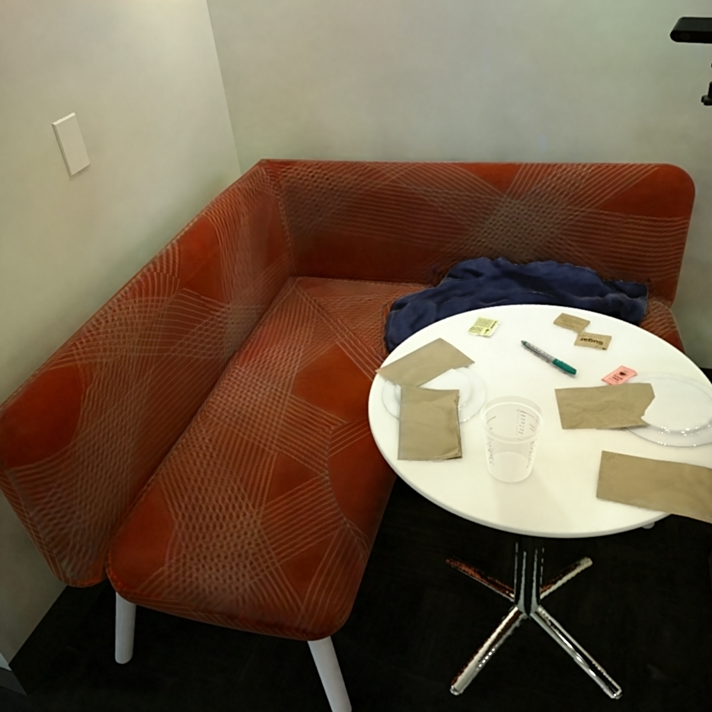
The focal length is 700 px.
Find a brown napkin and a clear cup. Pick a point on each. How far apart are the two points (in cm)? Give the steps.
Brown napkin: at (685, 498), depth ≈ 102.3 cm
Clear cup: at (524, 423), depth ≈ 109.0 cm
Offset in the image plane ≈ 24.4 cm
Depth offset = 109.0 - 102.3 = 6.7 cm
Distance = sqrt(offset in the image plane^2 + depth offset^2) = sqrt(24.4^2 + 6.7^2) = 25.3 cm
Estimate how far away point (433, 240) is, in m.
2.07
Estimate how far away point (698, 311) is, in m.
2.12
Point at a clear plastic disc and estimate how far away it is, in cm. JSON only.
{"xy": [466, 379], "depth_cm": 127.4}
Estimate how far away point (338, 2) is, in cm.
193.4
